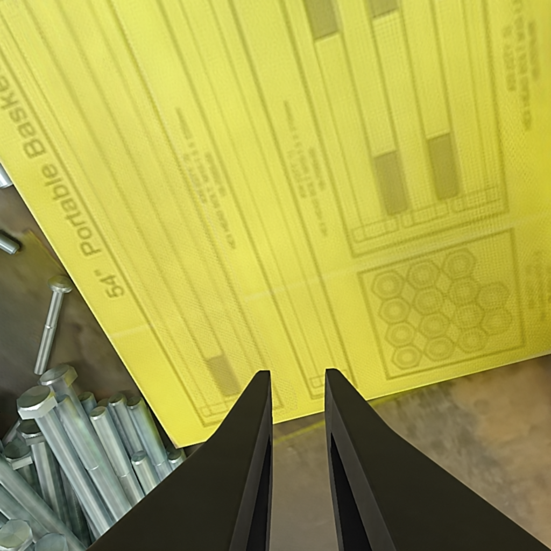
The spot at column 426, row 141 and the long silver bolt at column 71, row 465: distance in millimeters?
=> Roughly 233 millimetres in a straight line.
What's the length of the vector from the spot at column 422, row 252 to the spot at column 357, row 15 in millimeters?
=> Roughly 99 millimetres in a straight line.
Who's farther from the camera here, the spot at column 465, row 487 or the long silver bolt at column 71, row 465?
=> It's the long silver bolt at column 71, row 465.
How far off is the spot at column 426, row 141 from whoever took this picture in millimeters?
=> 184 millimetres from the camera.
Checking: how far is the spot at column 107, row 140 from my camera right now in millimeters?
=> 183 millimetres, roughly.
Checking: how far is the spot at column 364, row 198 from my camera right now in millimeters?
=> 195 millimetres or so.
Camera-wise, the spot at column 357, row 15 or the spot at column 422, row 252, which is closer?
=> The spot at column 357, row 15 is the nearer one.
